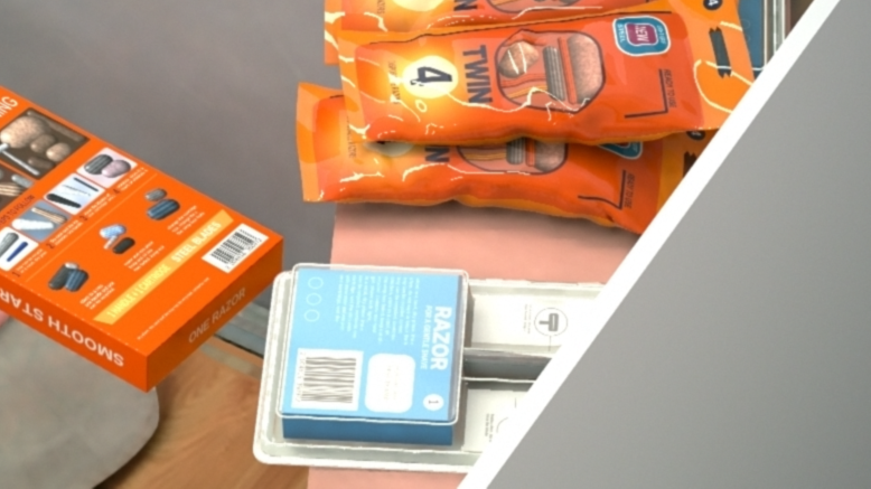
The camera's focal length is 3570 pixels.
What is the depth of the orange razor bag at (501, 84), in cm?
154.3
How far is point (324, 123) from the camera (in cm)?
156.9
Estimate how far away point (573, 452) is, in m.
0.842
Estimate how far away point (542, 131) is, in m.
1.530
